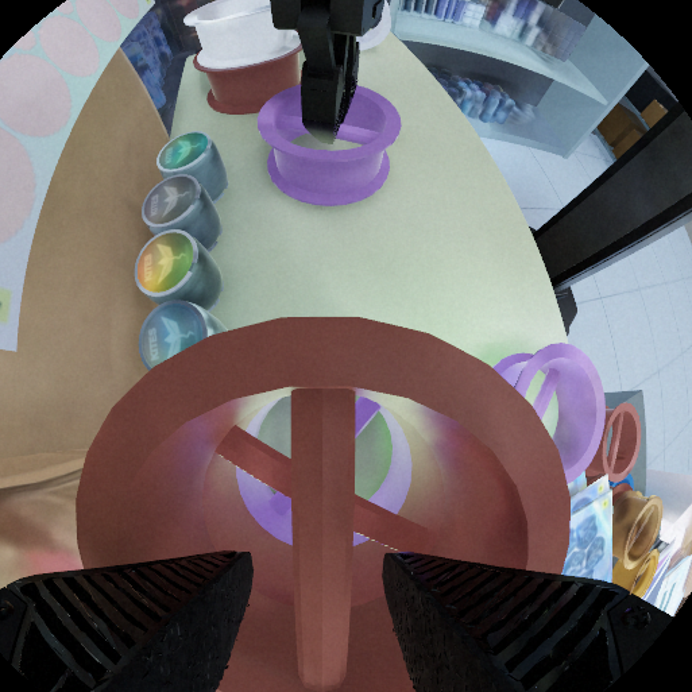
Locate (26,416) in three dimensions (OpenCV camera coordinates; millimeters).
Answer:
(-167, 36, 91)

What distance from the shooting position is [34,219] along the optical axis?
2.33 inches

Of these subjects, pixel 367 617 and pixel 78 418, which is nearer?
pixel 367 617

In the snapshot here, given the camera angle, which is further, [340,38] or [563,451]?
[563,451]

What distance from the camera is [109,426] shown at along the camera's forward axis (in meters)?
0.045

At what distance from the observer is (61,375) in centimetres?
12.3

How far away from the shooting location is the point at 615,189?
13.58 inches

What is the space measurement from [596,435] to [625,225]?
0.446 meters

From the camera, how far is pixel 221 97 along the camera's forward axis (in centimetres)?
27.4

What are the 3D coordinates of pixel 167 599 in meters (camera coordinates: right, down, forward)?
(-0.026, 0.038, 0.028)

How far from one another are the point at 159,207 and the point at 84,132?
0.095m

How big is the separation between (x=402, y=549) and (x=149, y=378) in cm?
12.3

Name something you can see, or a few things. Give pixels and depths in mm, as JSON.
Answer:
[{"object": "small blue-grey cylinder", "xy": [171, 196], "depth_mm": 195}]

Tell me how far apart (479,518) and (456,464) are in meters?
0.019

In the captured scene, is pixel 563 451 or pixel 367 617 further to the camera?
pixel 563 451

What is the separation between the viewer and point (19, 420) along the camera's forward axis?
0.279ft

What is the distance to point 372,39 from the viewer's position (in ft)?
1.008

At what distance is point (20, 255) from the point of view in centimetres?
5.5
